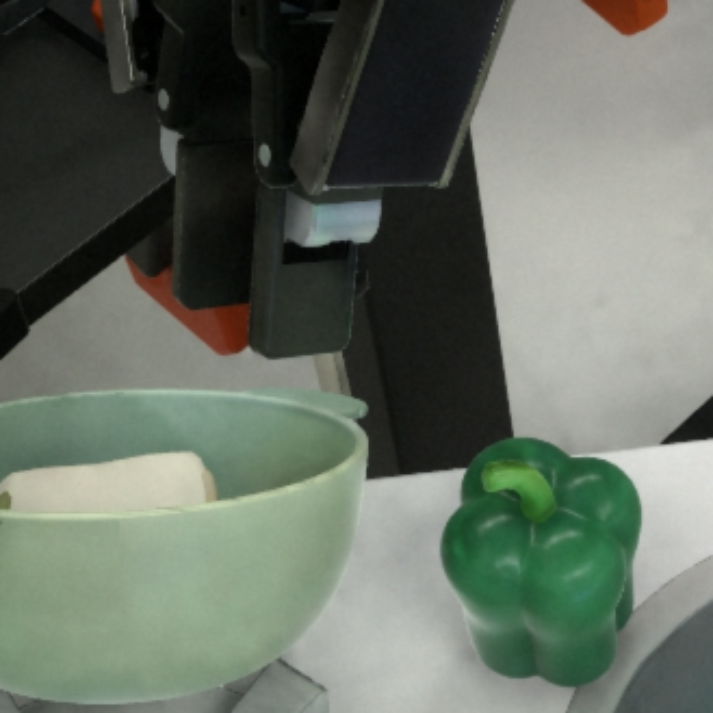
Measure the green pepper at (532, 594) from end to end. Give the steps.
Physical size ≈ 6.0 cm
Endpoints: (519, 677), (558, 446)
Size in the image = √((558 − 519)² + (677 − 446)²) = 234 px
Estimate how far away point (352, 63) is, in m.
0.48
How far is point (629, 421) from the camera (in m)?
1.80
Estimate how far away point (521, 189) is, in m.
1.95
